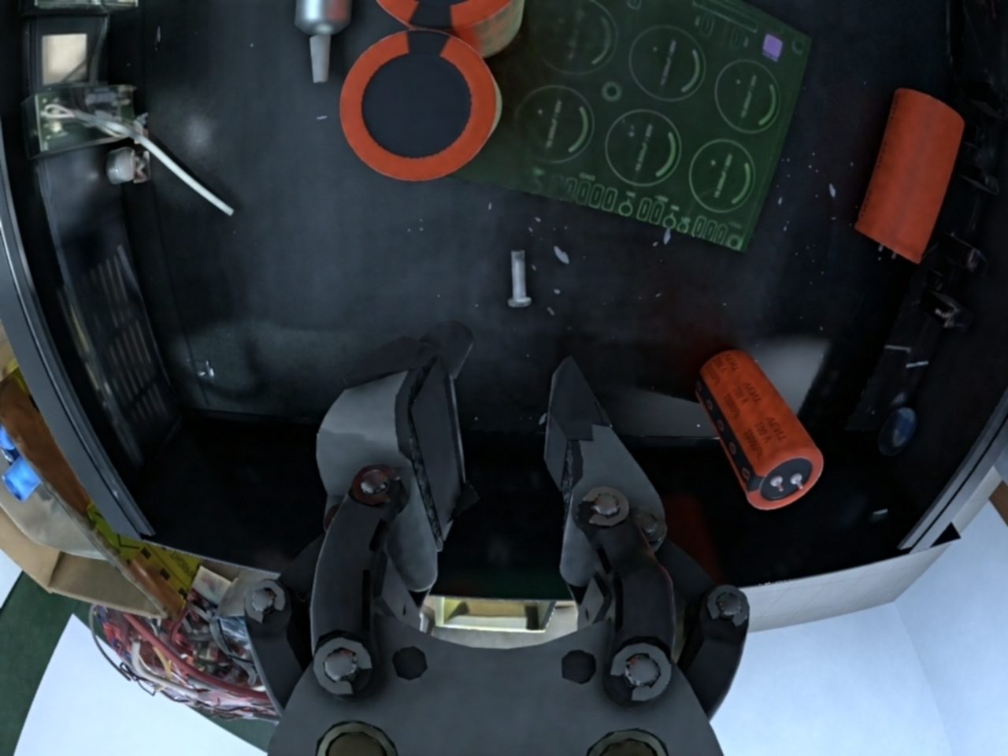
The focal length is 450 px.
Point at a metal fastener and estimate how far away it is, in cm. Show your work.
Position in the image: (520, 262)
Opposite edges: (519, 249), (519, 306)
Size in the image = 306 − 249 = 57 px
Actual size ≈ 2.3 cm
Depth = focal length × actual size ÷ size in the image = 450 × 2.3 ÷ 57 = 18.2 cm
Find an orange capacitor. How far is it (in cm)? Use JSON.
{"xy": [757, 444], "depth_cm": 15.5}
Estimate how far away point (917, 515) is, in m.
0.187
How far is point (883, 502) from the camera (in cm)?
20.5
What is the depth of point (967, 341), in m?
0.159
